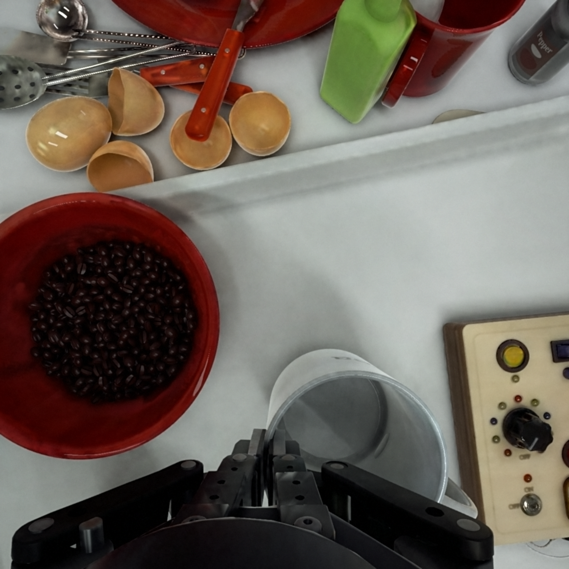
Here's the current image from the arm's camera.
Of the green bottle located at column 365, row 66 and the point at column 274, row 210, the one sitting further away is the point at column 274, row 210.
The eggshell located at column 129, row 117 sits 26.7 centimeters from the camera.
From the lens, the point at column 127, row 66 is about 29.2 centimeters away.
In the depth comparison of the point at column 382, row 515 and the point at column 449, row 438, the closer one is the point at column 382, row 515.
The distance from the camera to the red-handled knife located at column 206, row 118 is 26.1 centimeters.
Relative to the camera, the point at column 450, row 300 sits at a depth of 29.7 centimeters.
In camera coordinates, the point at column 28, row 78 has a depth of 28.9 centimeters.
The estimated depth of the point at column 146, row 171 from the camera is 29.6 centimeters.
